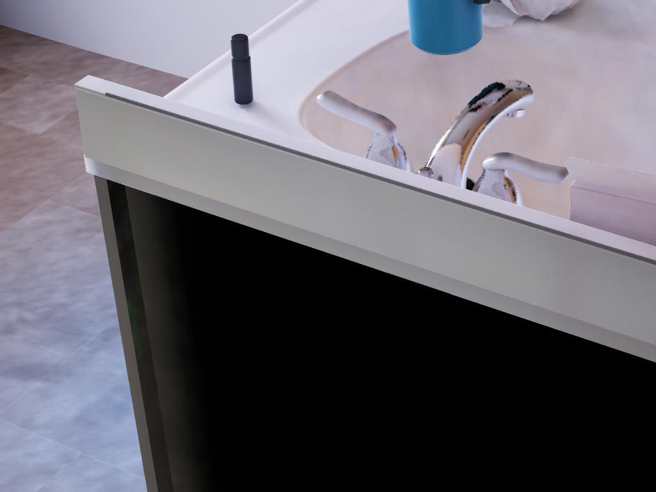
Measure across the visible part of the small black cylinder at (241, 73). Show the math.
True size ~ 6.5 cm
Edges: (239, 33), (244, 105)
Apparent size = sqrt((244 - 239)**2 + (105 - 33)**2) = 72 px
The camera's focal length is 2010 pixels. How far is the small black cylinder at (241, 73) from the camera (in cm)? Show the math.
Distance = focal length * true size / apparent size = 2010 * 6.5 / 72 = 181.5 cm
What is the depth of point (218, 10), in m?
3.337
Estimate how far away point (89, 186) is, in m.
3.186
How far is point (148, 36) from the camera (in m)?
3.467
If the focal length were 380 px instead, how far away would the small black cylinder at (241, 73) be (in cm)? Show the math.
Distance = focal length * true size / apparent size = 380 * 6.5 / 72 = 34.3 cm
